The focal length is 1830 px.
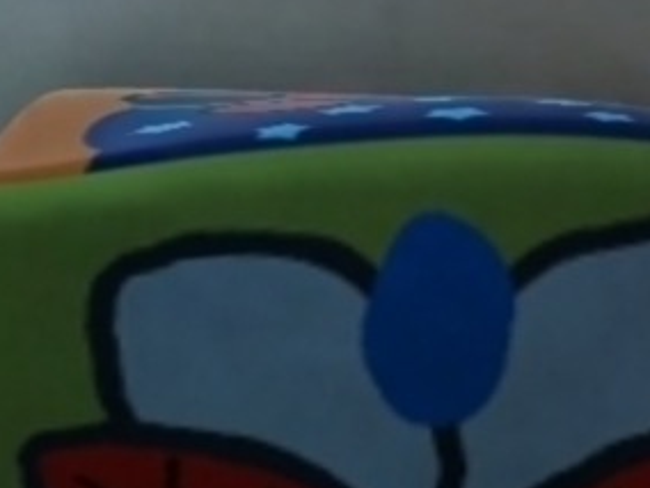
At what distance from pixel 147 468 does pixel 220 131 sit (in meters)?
0.028

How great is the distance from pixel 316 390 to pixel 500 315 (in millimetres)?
16

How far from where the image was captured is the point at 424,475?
148 mm

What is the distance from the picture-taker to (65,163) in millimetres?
148

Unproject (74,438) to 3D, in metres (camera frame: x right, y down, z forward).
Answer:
(-0.020, 0.016, 0.148)

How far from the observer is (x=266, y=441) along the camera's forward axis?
14.7 centimetres

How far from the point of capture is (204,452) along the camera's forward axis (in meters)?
0.148

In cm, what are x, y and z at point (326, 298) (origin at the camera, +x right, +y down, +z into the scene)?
(0.0, 0.4, 14.6)

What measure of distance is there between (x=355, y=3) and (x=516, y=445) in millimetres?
87

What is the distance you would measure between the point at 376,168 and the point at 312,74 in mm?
78

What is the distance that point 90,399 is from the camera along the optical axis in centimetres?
14.7

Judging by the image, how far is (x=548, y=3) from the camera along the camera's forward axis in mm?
221

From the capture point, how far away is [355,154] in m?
0.147

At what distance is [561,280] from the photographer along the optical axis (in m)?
0.147

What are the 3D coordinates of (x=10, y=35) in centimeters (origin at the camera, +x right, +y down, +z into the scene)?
(-3.8, -2.5, 22.2)

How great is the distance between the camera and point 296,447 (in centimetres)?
14.7
